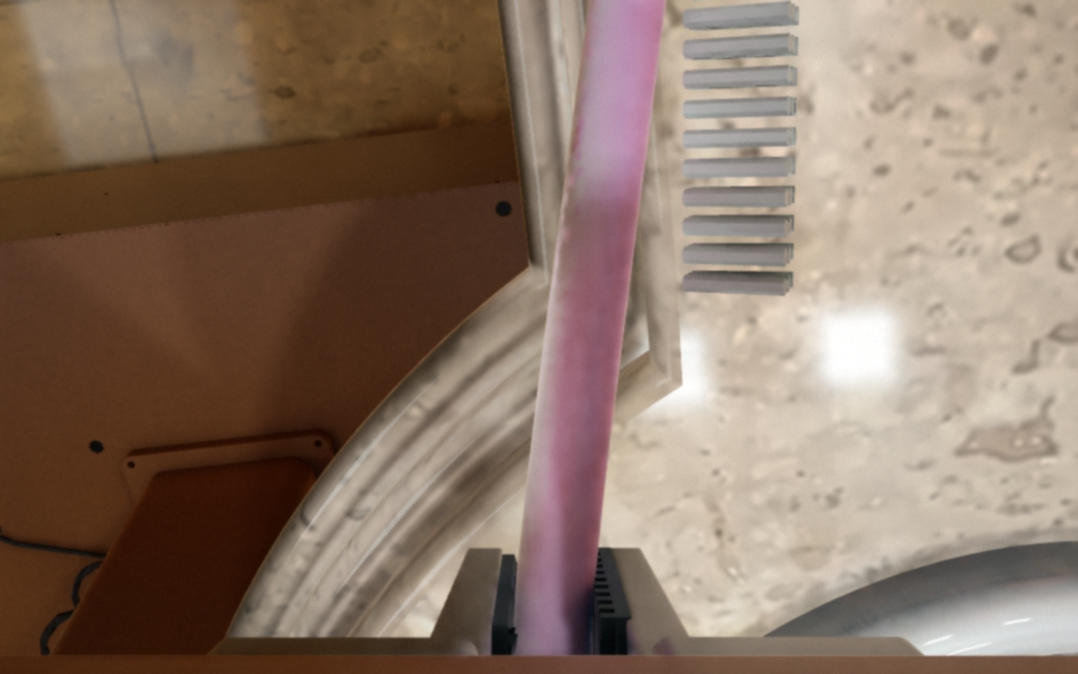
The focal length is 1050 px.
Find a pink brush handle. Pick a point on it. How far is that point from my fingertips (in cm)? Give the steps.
Where the fingertips would meet: pixel (554, 619), depth: about 17.5 cm
Pink brush handle: pixel (595, 269), depth: about 15.0 cm
Ahead = object depth - fingertip depth = 15.0 - 17.5 = -2.5 cm
Right of the fingertips: about 0.5 cm
Down from the fingertips: about -5.7 cm
Total distance = sqrt(ahead^2 + right^2 + down^2) = sqrt((-2.5)^2 + 0.5^2 + (-5.7)^2) = 6.2 cm
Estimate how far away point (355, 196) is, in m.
0.815
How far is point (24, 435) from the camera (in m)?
0.884
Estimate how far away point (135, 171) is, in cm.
97.7
